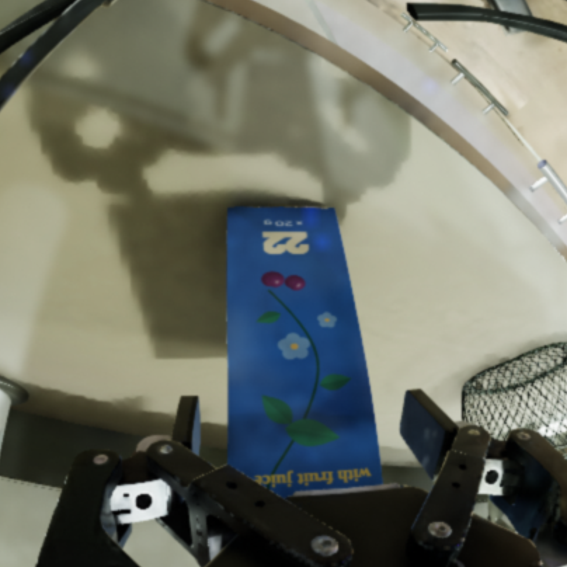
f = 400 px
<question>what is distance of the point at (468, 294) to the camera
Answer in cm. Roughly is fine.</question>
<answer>~28 centimetres</answer>
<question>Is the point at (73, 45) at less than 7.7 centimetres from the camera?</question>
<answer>no</answer>
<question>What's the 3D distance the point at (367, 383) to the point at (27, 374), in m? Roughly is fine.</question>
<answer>~0.40 metres</answer>
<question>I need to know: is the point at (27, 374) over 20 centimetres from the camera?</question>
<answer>yes</answer>
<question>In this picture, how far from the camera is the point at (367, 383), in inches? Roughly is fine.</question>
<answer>~6 inches</answer>
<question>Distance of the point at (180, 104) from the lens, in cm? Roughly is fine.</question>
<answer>~16 centimetres</answer>
